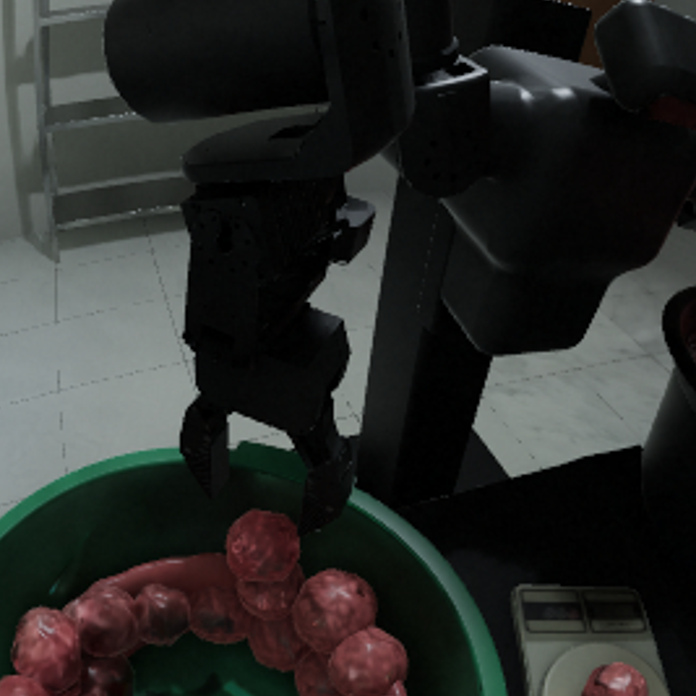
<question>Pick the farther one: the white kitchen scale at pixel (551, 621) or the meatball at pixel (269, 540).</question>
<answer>the white kitchen scale</answer>
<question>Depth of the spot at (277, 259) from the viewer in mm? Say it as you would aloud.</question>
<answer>two hundred eighty-three millimetres</answer>
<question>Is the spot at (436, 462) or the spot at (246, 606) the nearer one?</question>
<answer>the spot at (246, 606)</answer>
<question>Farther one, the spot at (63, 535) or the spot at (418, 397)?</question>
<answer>the spot at (418, 397)</answer>
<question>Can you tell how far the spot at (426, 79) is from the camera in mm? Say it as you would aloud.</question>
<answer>four hundred seventy-nine millimetres</answer>
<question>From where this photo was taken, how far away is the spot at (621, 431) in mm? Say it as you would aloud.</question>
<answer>two thousand fifty-four millimetres</answer>
